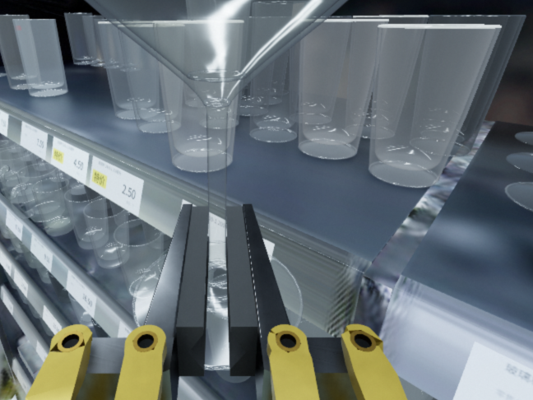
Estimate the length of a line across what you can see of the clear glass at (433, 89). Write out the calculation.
Actual size ≈ 12.9 cm
Endpoints: (426, 187), (439, 24)
Size in pixels = √((439 - 426)² + (187 - 24)²) = 164 px
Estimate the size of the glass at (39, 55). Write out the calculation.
Actual size ≈ 13.2 cm
Endpoints: (33, 19), (47, 96)
Size in pixels = √((47 - 33)² + (96 - 19)²) = 78 px
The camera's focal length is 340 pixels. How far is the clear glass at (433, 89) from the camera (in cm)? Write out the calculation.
Depth = focal length · actual size / size in pixels = 340 · 12.9 / 164 = 26.7 cm
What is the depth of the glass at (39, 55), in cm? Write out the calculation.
Depth = focal length · actual size / size in pixels = 340 · 13.2 / 78 = 57.5 cm
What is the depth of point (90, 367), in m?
0.082
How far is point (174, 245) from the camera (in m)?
0.127
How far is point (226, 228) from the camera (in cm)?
14.3
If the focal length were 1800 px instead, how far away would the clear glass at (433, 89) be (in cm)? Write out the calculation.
Depth = focal length · actual size / size in pixels = 1800 · 12.9 / 164 = 141.6 cm
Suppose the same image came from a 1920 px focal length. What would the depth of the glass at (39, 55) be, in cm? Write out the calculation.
Depth = focal length · actual size / size in pixels = 1920 · 13.2 / 78 = 324.9 cm
